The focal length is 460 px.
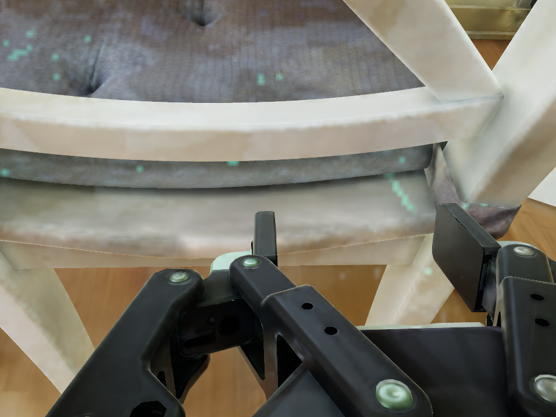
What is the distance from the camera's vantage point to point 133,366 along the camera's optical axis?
8.6 cm

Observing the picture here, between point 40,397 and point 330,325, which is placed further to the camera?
point 40,397

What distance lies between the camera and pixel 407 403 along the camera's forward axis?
0.070 metres

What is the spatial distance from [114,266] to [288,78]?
0.188m

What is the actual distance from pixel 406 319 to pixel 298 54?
0.231 metres

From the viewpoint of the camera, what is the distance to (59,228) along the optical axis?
268 mm

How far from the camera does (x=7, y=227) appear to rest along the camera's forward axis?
26.8cm

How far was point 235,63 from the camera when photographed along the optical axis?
344 mm

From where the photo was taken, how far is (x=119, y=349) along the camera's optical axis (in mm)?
90

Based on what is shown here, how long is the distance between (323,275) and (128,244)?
0.548m

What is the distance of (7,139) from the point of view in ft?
0.720

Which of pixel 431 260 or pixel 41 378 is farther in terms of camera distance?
pixel 41 378

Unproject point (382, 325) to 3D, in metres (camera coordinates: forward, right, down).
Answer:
(0.101, 0.023, 0.026)

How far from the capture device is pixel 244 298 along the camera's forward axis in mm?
113

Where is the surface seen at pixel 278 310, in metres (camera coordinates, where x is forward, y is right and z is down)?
(0.095, 0.000, 0.021)

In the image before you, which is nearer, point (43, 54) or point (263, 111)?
point (263, 111)

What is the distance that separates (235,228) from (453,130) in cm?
13.1

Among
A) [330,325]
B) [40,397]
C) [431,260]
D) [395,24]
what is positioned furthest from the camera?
[40,397]

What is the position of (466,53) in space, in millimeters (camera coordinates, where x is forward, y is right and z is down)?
(189, 76, -63)

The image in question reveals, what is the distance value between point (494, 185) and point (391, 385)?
0.663 ft

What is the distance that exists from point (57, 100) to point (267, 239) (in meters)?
0.135

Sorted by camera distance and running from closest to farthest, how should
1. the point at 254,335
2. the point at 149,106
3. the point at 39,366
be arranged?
the point at 254,335 < the point at 149,106 < the point at 39,366

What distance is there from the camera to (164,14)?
1.190 feet
